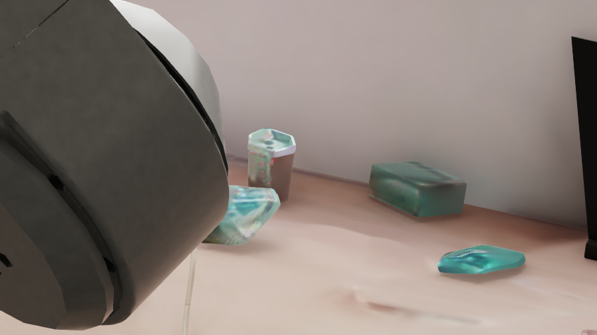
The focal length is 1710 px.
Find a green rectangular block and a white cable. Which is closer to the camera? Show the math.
Green rectangular block: at (396, 187), depth ~ 140.1 cm
White cable: at (189, 286), depth ~ 118.3 cm
Compare the depths: 118.3 < 140.1
Closer to the camera: white cable
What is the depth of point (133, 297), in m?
0.60
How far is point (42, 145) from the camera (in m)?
0.56
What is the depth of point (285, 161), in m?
1.38
